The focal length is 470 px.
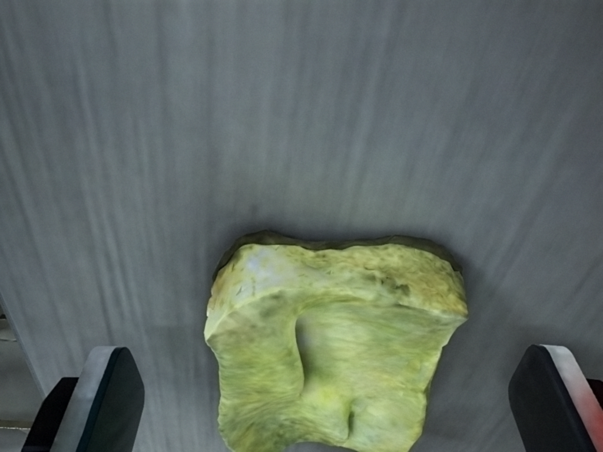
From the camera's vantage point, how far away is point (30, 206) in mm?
97

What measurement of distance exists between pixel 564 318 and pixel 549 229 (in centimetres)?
3.1

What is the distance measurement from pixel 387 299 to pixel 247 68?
0.153 ft

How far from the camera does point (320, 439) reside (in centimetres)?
12.4

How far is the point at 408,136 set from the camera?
85 mm

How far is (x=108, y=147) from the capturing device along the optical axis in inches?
3.45

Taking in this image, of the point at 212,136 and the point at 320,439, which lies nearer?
the point at 212,136

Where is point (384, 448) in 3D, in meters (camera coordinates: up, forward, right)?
(-0.056, 0.118, 0.021)

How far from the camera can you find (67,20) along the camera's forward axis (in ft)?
0.24

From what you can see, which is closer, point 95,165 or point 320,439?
point 95,165

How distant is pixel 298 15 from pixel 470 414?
0.13 meters

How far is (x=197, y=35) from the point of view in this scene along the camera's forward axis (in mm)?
74

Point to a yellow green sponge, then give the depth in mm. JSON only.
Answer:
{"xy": [317, 326], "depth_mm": 100}

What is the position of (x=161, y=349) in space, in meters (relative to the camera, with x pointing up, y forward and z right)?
(-0.033, 0.127, -0.038)

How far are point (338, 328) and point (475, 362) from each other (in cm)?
5.2

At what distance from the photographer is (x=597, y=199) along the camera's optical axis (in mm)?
94

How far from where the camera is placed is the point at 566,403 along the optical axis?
0.09 metres

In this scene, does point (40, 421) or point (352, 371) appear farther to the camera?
point (352, 371)
